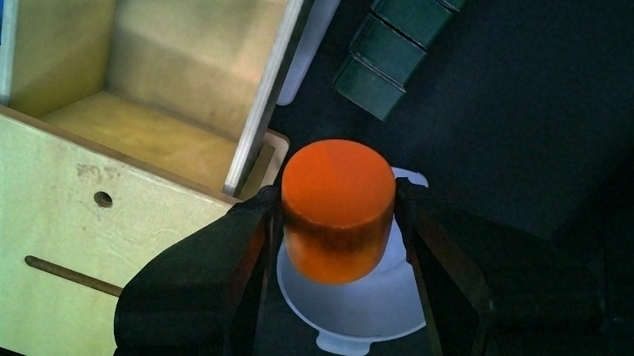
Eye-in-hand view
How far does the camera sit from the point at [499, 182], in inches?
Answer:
That's 11.6 in.
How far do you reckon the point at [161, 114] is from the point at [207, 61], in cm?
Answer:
roughly 4.8 cm
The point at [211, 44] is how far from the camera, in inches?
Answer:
Depth: 9.9 in.
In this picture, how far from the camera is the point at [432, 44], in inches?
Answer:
The camera is 10.1 in from the point at [432, 44].
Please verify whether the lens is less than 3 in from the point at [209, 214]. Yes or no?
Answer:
no
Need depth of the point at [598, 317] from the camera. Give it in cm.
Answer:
7.4 cm, roughly.
